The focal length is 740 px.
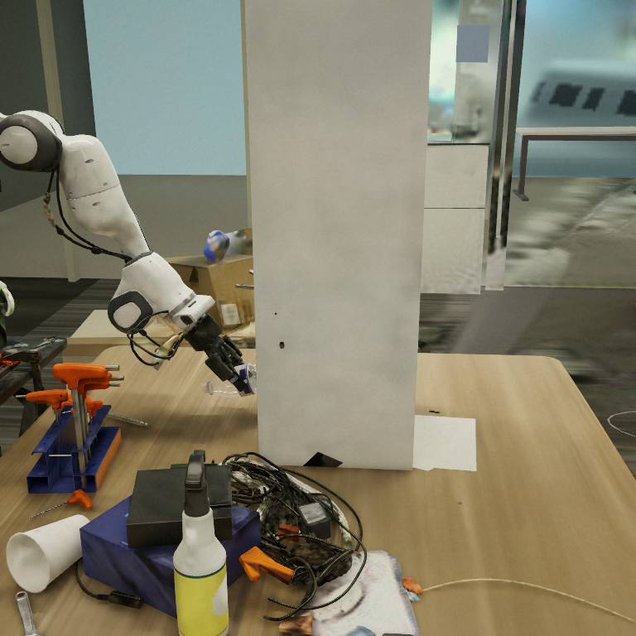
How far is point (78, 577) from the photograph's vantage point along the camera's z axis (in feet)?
3.634

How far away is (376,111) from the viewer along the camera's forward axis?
1.205 metres

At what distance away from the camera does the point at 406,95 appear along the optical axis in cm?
119.3

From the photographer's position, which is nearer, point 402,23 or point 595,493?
point 402,23

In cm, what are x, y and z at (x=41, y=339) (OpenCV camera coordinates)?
(-69.5, 5.5, 187.1)

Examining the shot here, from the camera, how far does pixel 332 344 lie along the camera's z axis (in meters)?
1.340

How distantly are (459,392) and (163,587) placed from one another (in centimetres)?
91.9

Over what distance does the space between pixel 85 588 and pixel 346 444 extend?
0.528 meters

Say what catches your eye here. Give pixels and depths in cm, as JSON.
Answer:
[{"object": "white cup", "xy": [53, 541], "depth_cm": 108.3}, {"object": "spray bottle", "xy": [202, 572], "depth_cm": 94.1}, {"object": "white shelf", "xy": [312, 86], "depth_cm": 120.1}, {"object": "black cable connector", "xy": [122, 600], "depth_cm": 104.8}]

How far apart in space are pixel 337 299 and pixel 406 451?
32.4 cm

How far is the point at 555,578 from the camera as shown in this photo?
1110 millimetres

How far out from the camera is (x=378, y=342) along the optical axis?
4.367 ft

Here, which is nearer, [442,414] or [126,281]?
[126,281]

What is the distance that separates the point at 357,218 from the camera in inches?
49.73

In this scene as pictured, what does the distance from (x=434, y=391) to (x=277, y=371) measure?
52.4 centimetres

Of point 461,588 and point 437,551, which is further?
point 437,551

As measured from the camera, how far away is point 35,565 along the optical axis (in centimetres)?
112.5

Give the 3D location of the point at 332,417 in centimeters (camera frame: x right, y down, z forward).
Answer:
(2.7, 18.6, 138.7)
